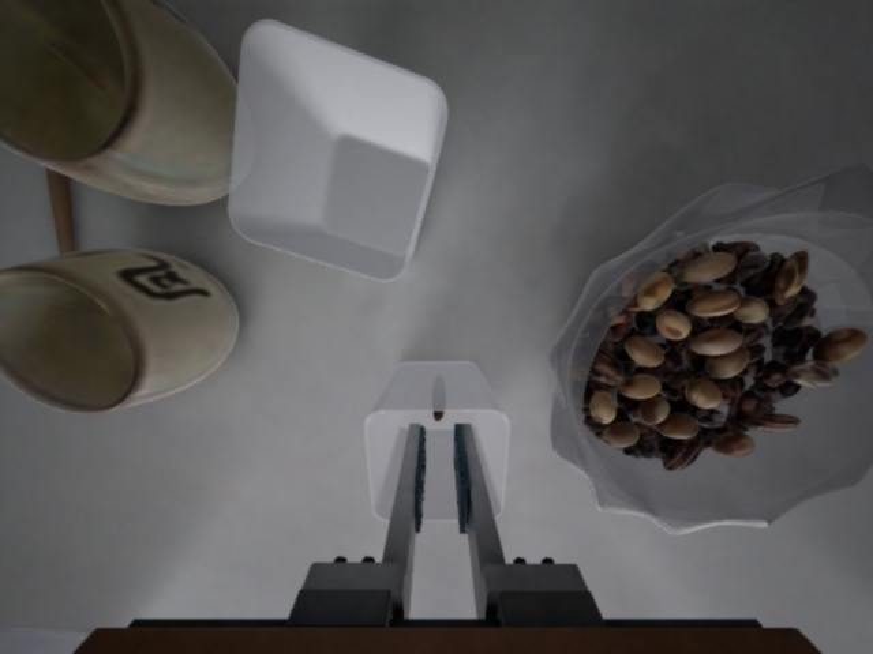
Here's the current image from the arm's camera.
Operator: How far left/right must the TCP travel to sit in line with the spot at column 776, row 307?
Robot: right 177 mm
Operator: How do I reposition the tool tip sideways and up or down so it's aimed at the brown nut at column 785, row 279?
Robot: right 164 mm, up 88 mm
Operator: Which is closest to the pincers, the white plastic cup at column 300, row 109 or the cream ceramic cup at column 63, row 305?
Robot: the white plastic cup
Operator: Forward gap along the gripper's pointing direction between gripper tips and the spot at column 776, row 307?
Robot: around 15 mm
Operator: Is the gripper more to the left than the spot at column 472, row 101 is?
Robot: yes
Operator: Does aligning the hand with the spot at column 285, row 507 involve moving right?
Robot: no
